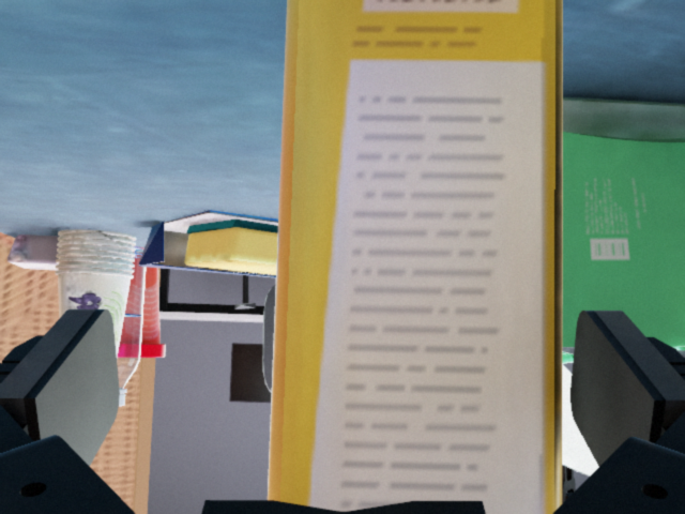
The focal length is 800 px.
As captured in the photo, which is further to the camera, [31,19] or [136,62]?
[136,62]

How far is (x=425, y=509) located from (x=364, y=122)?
0.08 metres

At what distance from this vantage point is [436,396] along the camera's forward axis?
14.5 cm

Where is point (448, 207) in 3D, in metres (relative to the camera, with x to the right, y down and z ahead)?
(0.020, -0.009, 0.149)

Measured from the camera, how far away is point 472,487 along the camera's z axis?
143mm

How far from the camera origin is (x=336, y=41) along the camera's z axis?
0.503ft

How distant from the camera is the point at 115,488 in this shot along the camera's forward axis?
3.809 feet

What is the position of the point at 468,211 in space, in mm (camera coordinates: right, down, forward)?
(23, -8, 149)

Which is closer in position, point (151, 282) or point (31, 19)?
point (31, 19)

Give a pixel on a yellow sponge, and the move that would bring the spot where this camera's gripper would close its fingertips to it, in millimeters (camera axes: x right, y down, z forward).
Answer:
(242,252), offset (-79, -21, 473)

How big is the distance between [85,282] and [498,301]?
64.9 cm

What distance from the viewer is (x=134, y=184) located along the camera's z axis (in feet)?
1.68

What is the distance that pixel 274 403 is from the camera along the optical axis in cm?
15.3

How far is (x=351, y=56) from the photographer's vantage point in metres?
0.15

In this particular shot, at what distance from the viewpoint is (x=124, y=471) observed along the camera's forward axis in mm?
1170

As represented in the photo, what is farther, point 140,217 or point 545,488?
point 140,217
